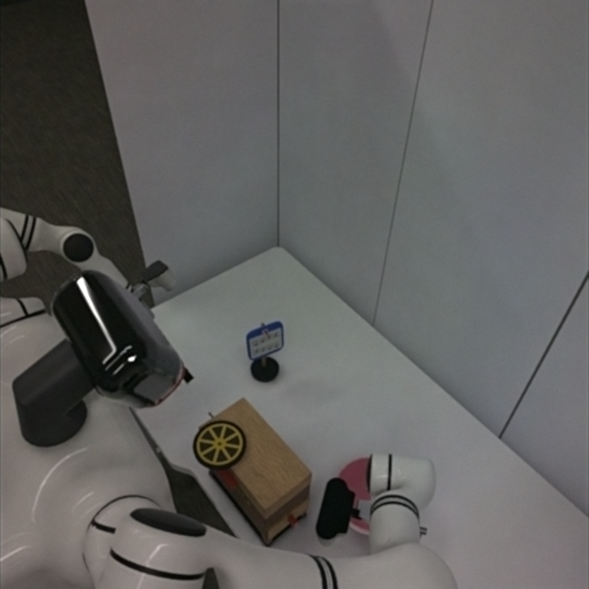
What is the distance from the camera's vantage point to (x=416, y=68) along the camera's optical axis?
1.02 meters

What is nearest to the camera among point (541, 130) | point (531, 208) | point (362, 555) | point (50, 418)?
point (50, 418)

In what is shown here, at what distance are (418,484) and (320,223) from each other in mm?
879

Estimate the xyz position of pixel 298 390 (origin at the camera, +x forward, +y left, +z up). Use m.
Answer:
(1.356, -0.010, -0.225)

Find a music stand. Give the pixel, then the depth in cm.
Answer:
(258, 370), 137.4 cm

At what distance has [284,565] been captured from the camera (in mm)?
508

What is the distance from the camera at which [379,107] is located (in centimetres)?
113.6

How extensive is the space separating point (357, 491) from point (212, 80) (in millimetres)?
916

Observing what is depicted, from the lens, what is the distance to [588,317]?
3.154ft

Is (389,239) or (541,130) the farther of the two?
(389,239)

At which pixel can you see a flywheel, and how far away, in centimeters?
(222, 436), 104.5 centimeters

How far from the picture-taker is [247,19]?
3.995 feet

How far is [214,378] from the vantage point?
1.38m

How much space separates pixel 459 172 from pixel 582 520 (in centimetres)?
73.3

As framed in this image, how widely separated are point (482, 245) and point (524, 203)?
0.14 metres

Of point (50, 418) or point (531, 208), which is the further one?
point (531, 208)

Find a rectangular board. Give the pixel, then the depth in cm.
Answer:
[256, 339], 127.3 cm

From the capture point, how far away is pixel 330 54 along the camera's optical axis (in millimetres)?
1181

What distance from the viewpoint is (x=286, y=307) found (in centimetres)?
153.5

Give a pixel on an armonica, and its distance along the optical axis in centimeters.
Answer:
[267,465], 101.5 centimeters

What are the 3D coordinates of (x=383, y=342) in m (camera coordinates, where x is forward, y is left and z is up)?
(1.461, -0.223, -0.121)
